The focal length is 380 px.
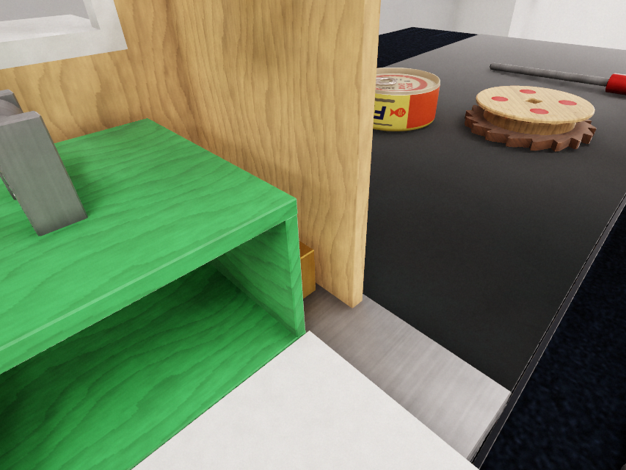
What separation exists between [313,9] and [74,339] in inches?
4.85

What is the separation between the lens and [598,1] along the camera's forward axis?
4.280ft

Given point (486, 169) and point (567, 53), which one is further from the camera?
point (567, 53)

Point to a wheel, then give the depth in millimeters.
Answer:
[544, 111], 279 millimeters

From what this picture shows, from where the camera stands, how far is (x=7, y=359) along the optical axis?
0.06m

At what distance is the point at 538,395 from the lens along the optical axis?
12.9cm

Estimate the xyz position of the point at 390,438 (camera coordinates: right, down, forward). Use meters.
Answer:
(0.020, 0.052, 0.097)

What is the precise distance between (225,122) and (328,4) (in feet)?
0.23

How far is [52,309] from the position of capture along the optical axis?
0.07 metres

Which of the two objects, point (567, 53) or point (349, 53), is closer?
point (349, 53)

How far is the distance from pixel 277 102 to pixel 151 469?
106 millimetres

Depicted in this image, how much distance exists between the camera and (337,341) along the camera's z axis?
0.425 feet

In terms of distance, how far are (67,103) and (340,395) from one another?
5.18 inches

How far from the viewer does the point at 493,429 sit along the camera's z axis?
0.389 feet

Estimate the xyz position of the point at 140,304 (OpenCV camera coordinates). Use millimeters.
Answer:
(-62, 25, 139)

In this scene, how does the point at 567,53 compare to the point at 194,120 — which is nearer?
the point at 194,120

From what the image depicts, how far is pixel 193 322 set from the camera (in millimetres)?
131

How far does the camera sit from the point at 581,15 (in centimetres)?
123.8

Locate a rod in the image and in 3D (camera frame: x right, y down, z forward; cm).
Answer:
(621,84), at (30.1, -14.7, 36.4)
